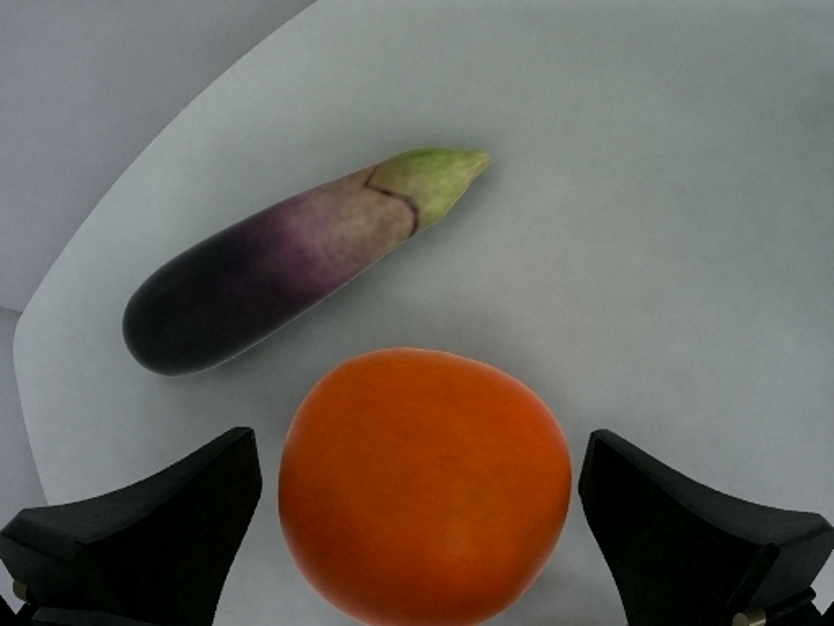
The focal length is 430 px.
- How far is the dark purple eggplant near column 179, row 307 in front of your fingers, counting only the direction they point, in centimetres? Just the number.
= 3.5
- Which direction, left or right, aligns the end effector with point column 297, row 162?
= left
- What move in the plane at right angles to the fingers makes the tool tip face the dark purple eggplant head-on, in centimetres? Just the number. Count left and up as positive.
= [8.5, 3.4]
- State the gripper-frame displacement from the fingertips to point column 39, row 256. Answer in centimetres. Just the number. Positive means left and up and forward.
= [28.5, 4.6, 14.2]
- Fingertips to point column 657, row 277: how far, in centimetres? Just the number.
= 10.0
